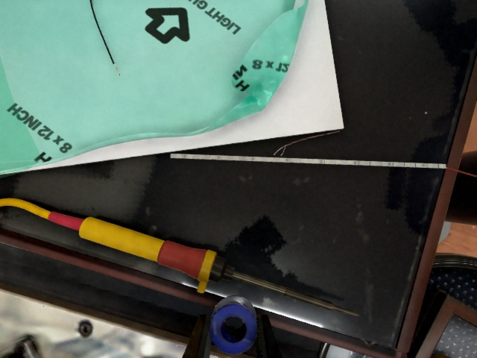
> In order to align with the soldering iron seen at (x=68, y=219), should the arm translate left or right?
left
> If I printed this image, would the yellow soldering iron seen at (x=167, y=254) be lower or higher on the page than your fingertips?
Higher
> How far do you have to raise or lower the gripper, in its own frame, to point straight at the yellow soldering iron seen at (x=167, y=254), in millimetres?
up 48
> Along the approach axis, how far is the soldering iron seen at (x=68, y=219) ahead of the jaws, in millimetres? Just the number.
18
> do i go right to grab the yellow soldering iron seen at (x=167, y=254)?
No
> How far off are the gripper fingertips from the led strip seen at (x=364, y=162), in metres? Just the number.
0.149
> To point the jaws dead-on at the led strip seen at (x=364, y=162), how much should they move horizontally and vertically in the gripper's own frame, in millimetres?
right 96 / up 110
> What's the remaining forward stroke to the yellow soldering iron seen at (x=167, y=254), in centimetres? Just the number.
0.9
